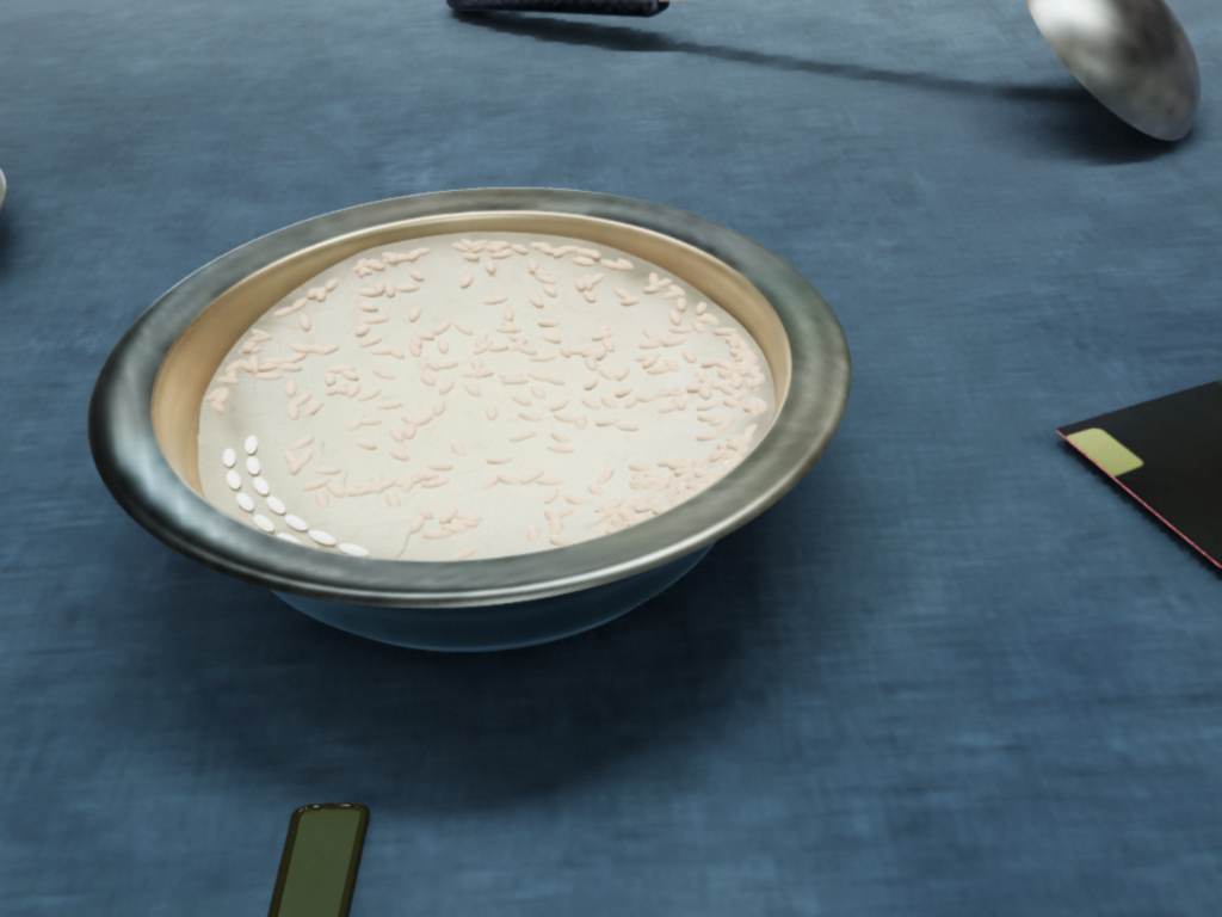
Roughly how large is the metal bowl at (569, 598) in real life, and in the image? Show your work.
Actual span ≈ 12.9 cm
Edges: (88, 419), (842, 419)
Span in the image = 842 − 88 = 754 px
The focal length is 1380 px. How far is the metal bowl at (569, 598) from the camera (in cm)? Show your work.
Distance from the camera = focal length × actual span / span in the image = 1380 × 12.9 / 754 = 23.6 cm
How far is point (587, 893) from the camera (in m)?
0.20
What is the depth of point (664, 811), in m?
0.21
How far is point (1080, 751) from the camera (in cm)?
22.3
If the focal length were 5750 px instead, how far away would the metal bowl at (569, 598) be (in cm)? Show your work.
Distance from the camera = focal length × actual span / span in the image = 5750 × 12.9 / 754 = 98.4 cm
